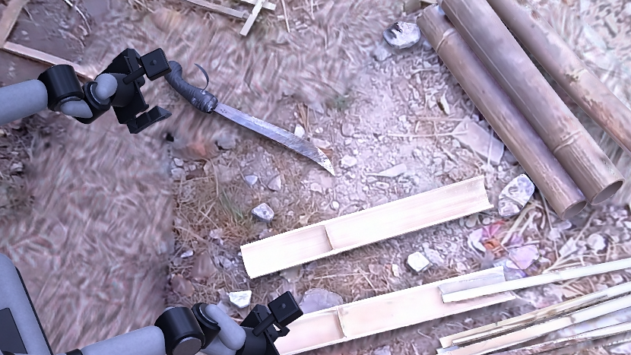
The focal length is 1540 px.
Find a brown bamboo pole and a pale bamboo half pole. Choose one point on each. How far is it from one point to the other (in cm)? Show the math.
Brown bamboo pole: pixel (549, 43), depth ≈ 317.3 cm
Pale bamboo half pole: pixel (414, 304), depth ≈ 299.0 cm
Difference across the image ≈ 61.1 cm
Depth difference = 317.3 - 299.0 = 18.3 cm
Straight-line distance = √(difference across the image² + depth difference²) = √(61.1² + 18.3²) = 63.8 cm
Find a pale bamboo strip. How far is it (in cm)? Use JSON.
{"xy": [556, 278], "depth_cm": 301.7}
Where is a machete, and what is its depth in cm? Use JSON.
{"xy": [204, 102], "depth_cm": 315.1}
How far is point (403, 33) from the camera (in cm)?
325.5
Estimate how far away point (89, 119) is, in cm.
256.4
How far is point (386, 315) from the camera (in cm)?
298.1
